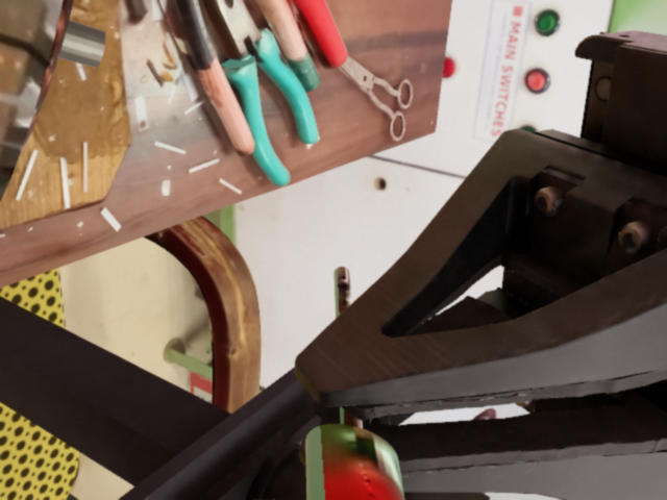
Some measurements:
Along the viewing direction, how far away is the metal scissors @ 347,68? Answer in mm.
502 millimeters

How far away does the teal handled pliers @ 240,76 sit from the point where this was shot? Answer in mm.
401 millimeters

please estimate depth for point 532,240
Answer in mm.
152 millimeters

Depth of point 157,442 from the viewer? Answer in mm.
510 millimeters

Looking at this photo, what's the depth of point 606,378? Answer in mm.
116 millimeters

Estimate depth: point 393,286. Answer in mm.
133 millimeters

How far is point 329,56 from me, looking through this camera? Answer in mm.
459 millimeters

